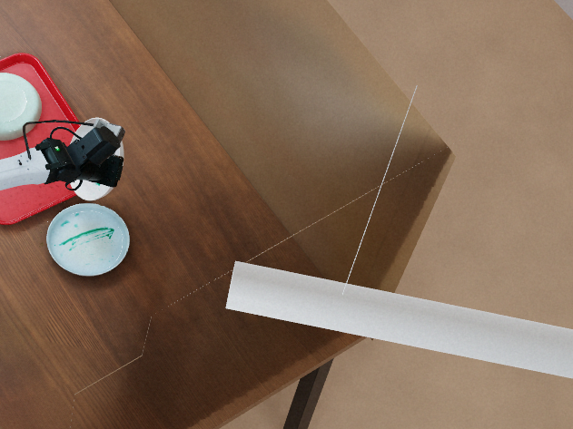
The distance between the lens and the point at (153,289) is 12ft.
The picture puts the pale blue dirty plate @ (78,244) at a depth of 12ft.
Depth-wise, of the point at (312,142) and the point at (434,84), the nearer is the point at (312,142).
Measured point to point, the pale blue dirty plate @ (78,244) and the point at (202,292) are 1ft apart.
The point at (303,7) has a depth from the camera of 11ft.
